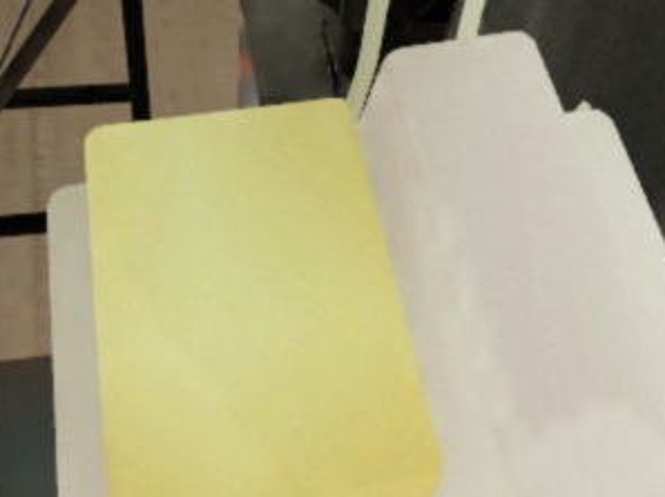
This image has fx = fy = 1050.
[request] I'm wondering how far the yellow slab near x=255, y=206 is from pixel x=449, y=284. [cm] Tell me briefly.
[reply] Looks like 5.0 cm.
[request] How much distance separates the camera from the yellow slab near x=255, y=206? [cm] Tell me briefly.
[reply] Approximately 23.4 cm.
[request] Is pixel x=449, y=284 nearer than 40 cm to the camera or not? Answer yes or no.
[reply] Yes
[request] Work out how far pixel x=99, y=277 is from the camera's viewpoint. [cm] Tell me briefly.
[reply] Somewhere near 22.4 cm.
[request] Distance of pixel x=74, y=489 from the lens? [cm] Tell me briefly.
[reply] Roughly 21.5 cm from the viewpoint.
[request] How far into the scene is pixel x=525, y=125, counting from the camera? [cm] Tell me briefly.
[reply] Somewhere near 22.6 cm.
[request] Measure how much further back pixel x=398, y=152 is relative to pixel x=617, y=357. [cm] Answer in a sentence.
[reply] Pixel x=398, y=152 is 3.9 cm farther back.
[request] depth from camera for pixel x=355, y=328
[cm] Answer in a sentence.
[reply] It's roughly 21.7 cm from the lens.
